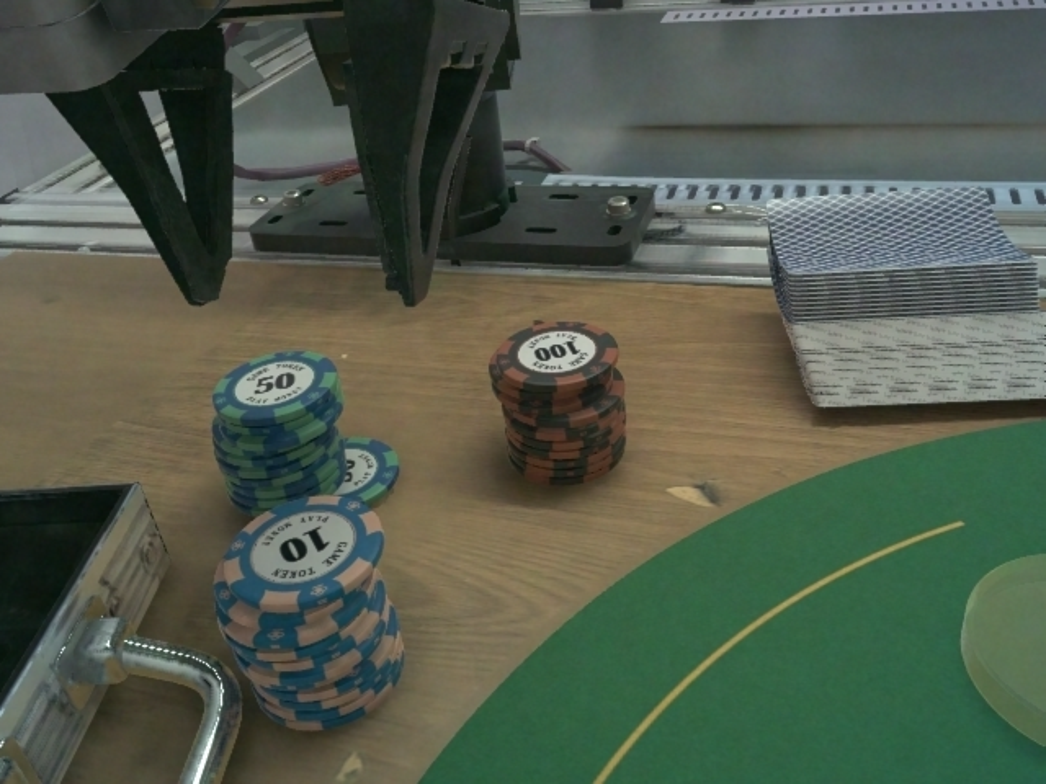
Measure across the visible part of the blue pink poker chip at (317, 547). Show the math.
True size: about 3.9 cm
Edges: (227, 584), (380, 523)
Size in pixels = sqrt((380 - 227)^2 + (584 - 523)^2) = 165 px
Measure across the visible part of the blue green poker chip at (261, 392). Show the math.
True size: about 4.0 cm
Edges: (214, 409), (336, 368)
Size in pixels = sqrt((336 - 214)^2 + (409 - 368)^2) = 129 px
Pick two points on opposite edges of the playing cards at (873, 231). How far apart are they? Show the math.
True size: about 8.2 cm
Edges: (771, 237), (1000, 224)
Size in pixels = sqrt((1000 - 771)^2 + (237 - 224)^2) = 229 px
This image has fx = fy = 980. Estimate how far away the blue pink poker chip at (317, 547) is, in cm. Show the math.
Distance from the camera = focal length * true size / size in pixels = 980 * 3.9 / 165 = 23.2 cm
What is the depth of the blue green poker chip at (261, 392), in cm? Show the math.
Distance from the camera = focal length * true size / size in pixels = 980 * 4.0 / 129 = 30.4 cm
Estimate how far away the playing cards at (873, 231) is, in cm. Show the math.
Distance from the camera = focal length * true size / size in pixels = 980 * 8.2 / 229 = 35.1 cm
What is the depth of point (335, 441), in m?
0.319
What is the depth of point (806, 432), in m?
0.327
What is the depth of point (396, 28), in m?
0.210
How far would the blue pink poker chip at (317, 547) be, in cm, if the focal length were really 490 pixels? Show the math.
Distance from the camera = focal length * true size / size in pixels = 490 * 3.9 / 165 = 11.6 cm
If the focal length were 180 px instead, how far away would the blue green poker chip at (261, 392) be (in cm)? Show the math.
Distance from the camera = focal length * true size / size in pixels = 180 * 4.0 / 129 = 5.6 cm
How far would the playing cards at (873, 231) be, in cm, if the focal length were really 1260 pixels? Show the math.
Distance from the camera = focal length * true size / size in pixels = 1260 * 8.2 / 229 = 45.1 cm
